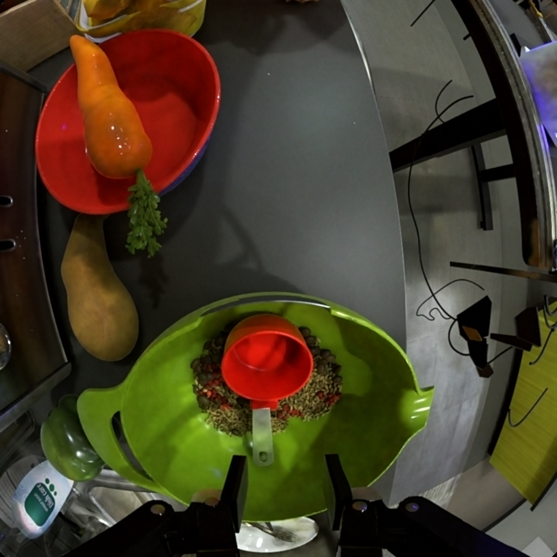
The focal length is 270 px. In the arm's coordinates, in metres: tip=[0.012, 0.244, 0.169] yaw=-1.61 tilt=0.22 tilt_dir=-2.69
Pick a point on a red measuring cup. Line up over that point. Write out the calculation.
Red measuring cup: at (278, 347)
Spot straight below the gripper: (272, 391)
Error right in the picture ≈ 0.007 m
Error up in the picture ≈ 0.028 m
Picture right, in the arm's axes = (cos(yaw), sin(yaw)) = (cos(-1.61), sin(-1.61)) = (-0.039, -0.999)
Picture up, in the arm's axes = (-sin(yaw), cos(yaw)) = (0.999, -0.039)
Move = error right × picture right + error up × picture up = 0.007 × (-0.039, -0.999) + 0.028 × (0.999, -0.039) = (0.028, -0.008) m
Target = tip + move = (0.012, 0.244) + (0.028, -0.008) = (0.040, 0.236) m
Length of the move = √(0.028² + (-0.008)²) = 0.029 m
Lined up to begin with (within 0.02 m)? 0.029 ≥ 0.02, so no
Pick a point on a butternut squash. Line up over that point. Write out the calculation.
Butternut squash: at (100, 301)
Spot straight below the gripper: (272, 391)
Error right in the picture ≈ -0.116 m
Error up in the picture ≈ 0.073 m
Picture right, in the arm's axes = (cos(yaw), sin(yaw)) = (cos(-1.61), sin(-1.61)) = (-0.039, -0.999)
Picture up, in the arm's axes = (-sin(yaw), cos(yaw)) = (0.999, -0.039)
Move = error right × picture right + error up × picture up = -0.116 × (-0.039, -0.999) + 0.073 × (0.999, -0.039) = (0.077, 0.113) m
Target = tip + move = (0.012, 0.244) + (0.077, 0.113) = (0.089, 0.357) m
Length of the move = √(0.077² + 0.113²) = 0.137 m
Lined up to begin with (within 0.02 m)? 0.137 ≥ 0.02, so no
